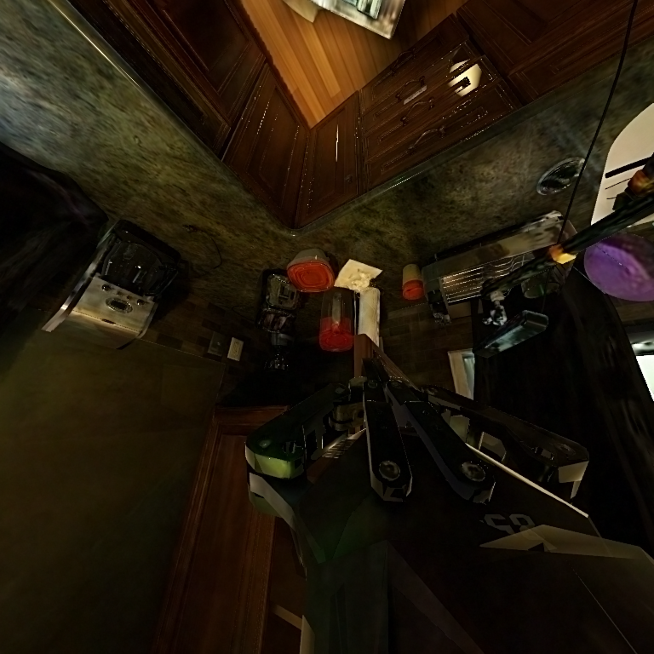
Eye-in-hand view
Of the surface at <271, 20> and the cabinet door at <216, 33>, the one with the larger depth is the surface at <271, 20>.
The distance from the coffee maker at <130, 267> to the cabinet drawer at <438, 73> is 117 cm.
Checking the surface at <42, 535> against the surface at <9, 119>, the one with less depth is the surface at <9, 119>.
The distance separating the cabinet door at <216, 33> and the surface at <42, 535> is roughly 155 cm.
